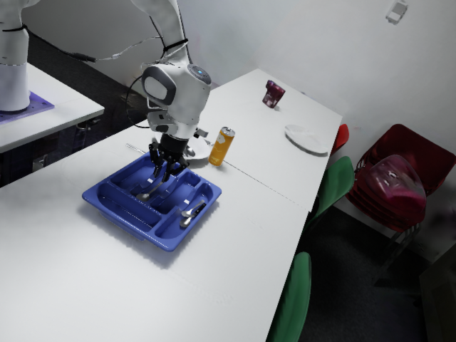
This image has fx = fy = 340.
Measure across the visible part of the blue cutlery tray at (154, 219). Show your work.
True size ≈ 28.2 cm
Edges: (115, 172), (195, 224)
Size in the image = sqrt((195 - 115)^2 + (224 - 172)^2) = 95 px
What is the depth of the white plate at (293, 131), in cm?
182.5
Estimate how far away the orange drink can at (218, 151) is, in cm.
130.1
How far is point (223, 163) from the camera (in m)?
1.334
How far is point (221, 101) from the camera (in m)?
1.830
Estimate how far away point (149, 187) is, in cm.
105.0
